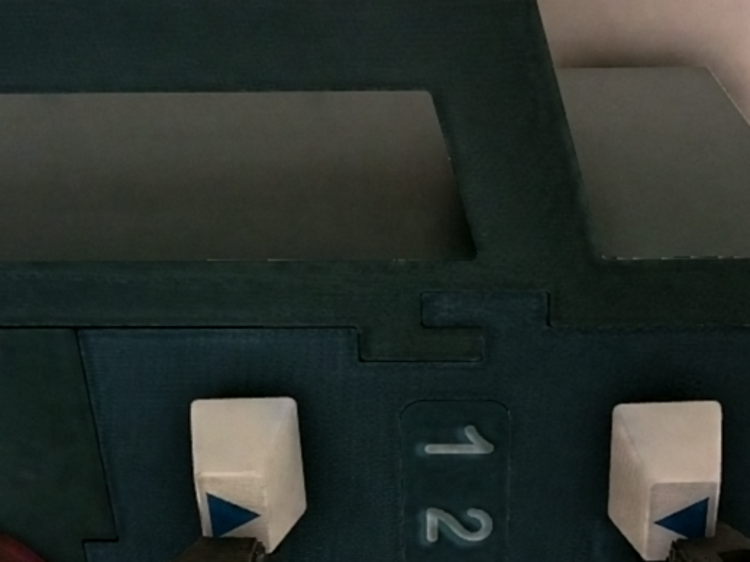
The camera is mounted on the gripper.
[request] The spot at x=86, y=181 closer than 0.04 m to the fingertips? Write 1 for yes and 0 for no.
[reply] 0
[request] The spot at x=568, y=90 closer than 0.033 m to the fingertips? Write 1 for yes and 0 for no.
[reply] 0
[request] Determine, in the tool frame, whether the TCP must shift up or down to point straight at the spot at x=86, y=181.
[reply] up
